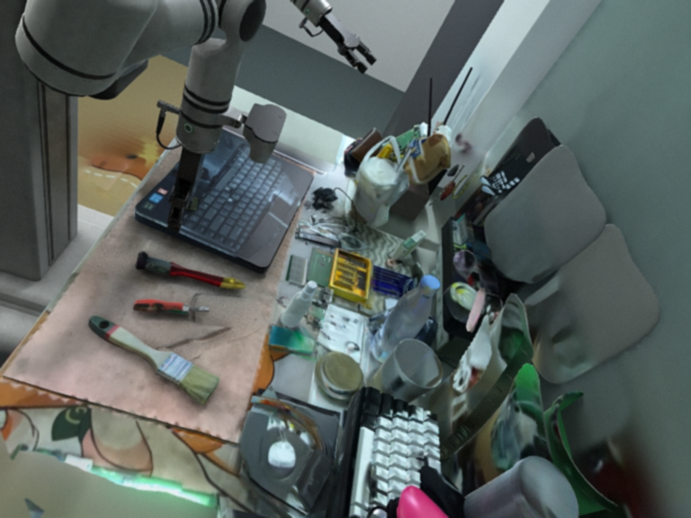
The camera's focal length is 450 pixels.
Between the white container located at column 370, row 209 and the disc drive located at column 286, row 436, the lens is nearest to the disc drive.
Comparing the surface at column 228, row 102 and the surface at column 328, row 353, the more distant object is the surface at column 328, row 353.
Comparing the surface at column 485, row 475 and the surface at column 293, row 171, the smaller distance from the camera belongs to the surface at column 485, row 475.
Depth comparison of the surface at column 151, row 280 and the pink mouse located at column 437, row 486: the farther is the surface at column 151, row 280.
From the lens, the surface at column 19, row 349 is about 58.1 centimetres away.
